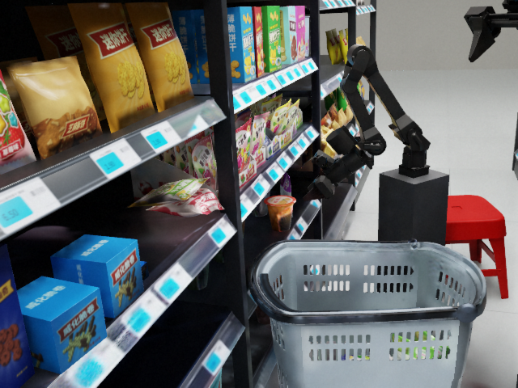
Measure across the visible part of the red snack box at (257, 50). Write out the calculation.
True size ≈ 14.7 cm
Edge pixels: (256, 7), (259, 75)
Size in pixels = √((259 - 256)² + (75 - 7)²) = 68 px
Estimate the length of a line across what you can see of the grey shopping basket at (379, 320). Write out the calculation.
True size ≈ 41.3 cm
Edge pixels: (264, 312), (483, 312)
Size in pixels = 483 - 264 = 219 px
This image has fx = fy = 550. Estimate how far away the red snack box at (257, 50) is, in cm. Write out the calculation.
Depth = focal length × true size / size in pixels = 550 × 14.7 / 68 = 118.9 cm
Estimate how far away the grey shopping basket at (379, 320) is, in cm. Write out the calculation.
Depth = focal length × true size / size in pixels = 550 × 41.3 / 219 = 103.7 cm
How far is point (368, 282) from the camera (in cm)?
139.1
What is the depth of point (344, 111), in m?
2.398
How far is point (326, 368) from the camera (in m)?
1.124
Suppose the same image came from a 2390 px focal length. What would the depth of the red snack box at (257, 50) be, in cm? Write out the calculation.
Depth = focal length × true size / size in pixels = 2390 × 14.7 / 68 = 516.7 cm
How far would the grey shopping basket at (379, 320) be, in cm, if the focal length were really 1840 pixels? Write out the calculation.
Depth = focal length × true size / size in pixels = 1840 × 41.3 / 219 = 347.0 cm
